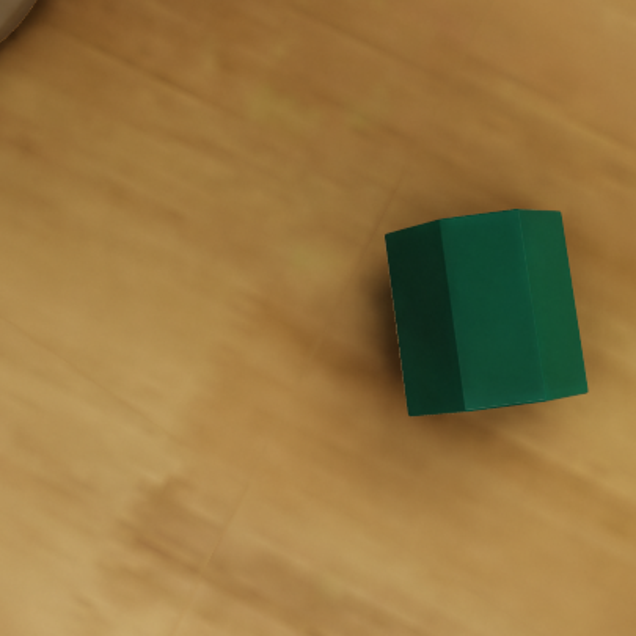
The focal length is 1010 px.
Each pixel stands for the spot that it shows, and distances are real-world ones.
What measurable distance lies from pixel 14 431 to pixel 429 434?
0.312 feet

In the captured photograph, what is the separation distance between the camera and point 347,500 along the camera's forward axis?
23.2 centimetres

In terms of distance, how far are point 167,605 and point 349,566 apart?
0.042m

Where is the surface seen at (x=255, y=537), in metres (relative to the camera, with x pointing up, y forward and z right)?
(-0.049, 0.234, -0.014)

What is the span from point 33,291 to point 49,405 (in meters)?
0.027

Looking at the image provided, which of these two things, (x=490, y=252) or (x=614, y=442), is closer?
(x=490, y=252)

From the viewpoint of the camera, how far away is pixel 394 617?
23.0 centimetres

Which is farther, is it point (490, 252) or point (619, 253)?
point (619, 253)

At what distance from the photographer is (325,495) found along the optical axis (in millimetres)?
233

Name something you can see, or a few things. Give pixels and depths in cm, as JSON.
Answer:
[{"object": "green octagonal block", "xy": [497, 286], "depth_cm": 19.5}]

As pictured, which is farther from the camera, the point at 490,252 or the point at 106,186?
the point at 106,186

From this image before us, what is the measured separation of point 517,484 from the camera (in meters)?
0.229

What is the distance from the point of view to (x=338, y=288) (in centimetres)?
23.5

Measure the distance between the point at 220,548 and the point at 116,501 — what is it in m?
0.026

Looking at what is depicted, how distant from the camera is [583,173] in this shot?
232 millimetres

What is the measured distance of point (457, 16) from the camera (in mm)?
236

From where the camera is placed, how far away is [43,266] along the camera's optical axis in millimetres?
241

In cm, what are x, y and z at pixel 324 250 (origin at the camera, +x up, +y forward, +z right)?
(1.6, 23.6, 0.2)
